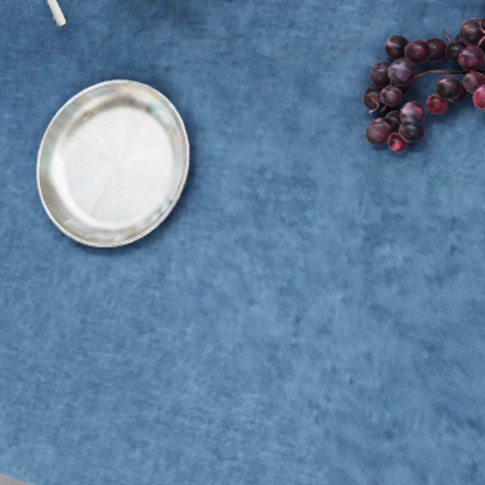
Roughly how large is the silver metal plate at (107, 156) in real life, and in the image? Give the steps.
Real size ≈ 14.0 cm
Opposite edges: (113, 80), (113, 246)
Size in the image = 246 − 80 = 166 px
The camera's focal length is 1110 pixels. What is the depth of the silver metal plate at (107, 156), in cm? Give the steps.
Depth = focal length × real size ÷ size in the image = 1110 × 14.0 ÷ 166 = 93.6 cm
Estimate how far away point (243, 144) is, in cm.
87.3
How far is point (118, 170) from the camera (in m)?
0.918
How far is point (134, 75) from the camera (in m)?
0.929
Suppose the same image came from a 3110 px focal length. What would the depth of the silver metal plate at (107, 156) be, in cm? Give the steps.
Depth = focal length × real size ÷ size in the image = 3110 × 14.0 ÷ 166 = 262.3 cm
